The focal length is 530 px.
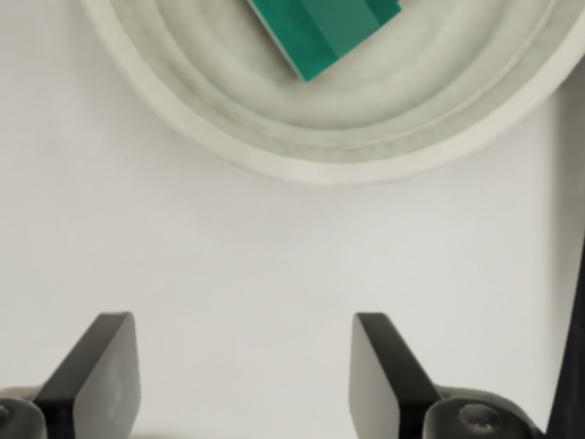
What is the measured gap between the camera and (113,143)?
0.212m

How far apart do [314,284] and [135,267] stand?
3.08 inches

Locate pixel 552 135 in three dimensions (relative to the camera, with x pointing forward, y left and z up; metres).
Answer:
(0.224, -0.103, 0.032)

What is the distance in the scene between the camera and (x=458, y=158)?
16.2 cm

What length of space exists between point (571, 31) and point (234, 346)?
169 mm

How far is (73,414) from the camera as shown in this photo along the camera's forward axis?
65 mm

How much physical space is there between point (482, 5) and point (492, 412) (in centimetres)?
16.9

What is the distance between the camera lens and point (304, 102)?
0.199 meters

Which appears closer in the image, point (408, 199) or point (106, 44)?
point (106, 44)

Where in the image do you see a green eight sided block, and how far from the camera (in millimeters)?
(314, 30), 169 millimeters

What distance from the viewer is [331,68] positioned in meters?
0.205

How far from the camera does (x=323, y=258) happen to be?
9.00 inches

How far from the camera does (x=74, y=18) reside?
0.202 meters

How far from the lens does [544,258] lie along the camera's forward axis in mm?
235

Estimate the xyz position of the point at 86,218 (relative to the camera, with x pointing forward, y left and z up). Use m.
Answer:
(0.218, 0.088, 0.000)

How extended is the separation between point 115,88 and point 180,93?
2.64 inches

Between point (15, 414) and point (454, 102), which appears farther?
point (454, 102)

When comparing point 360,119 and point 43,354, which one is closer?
point 360,119
